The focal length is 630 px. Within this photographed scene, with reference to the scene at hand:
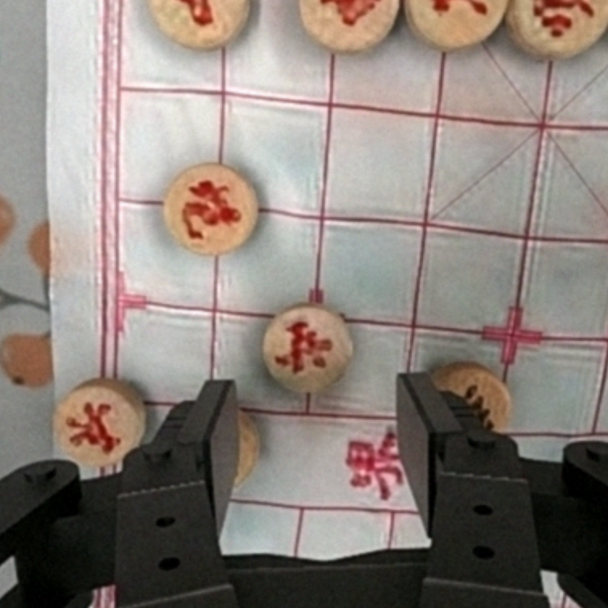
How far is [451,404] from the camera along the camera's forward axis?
0.141 metres

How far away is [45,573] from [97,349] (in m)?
0.090

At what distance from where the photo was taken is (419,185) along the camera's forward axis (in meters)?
0.174

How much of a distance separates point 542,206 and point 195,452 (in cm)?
11.7

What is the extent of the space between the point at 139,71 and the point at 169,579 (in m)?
0.139

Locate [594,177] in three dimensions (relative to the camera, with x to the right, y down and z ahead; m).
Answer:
(0.080, -0.035, 0.174)

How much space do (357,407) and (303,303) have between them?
3.7cm

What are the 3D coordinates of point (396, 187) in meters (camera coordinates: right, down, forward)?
(0.026, -0.032, 0.174)

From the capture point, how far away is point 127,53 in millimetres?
168

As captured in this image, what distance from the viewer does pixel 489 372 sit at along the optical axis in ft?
0.583

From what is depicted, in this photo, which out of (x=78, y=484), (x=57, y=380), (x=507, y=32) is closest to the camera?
(x=78, y=484)

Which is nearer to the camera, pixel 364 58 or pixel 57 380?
pixel 364 58

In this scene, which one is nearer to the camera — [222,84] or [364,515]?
[222,84]

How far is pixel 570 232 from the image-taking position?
0.177m

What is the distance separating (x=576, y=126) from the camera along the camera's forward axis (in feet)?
0.561

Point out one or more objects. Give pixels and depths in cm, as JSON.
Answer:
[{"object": "wooden xiangqi disc", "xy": [560, 5], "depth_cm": 15.5}, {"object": "wooden chess piece red soldier", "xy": [309, 351], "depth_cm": 17.5}]

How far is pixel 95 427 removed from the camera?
180 mm

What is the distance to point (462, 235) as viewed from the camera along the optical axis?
0.581ft
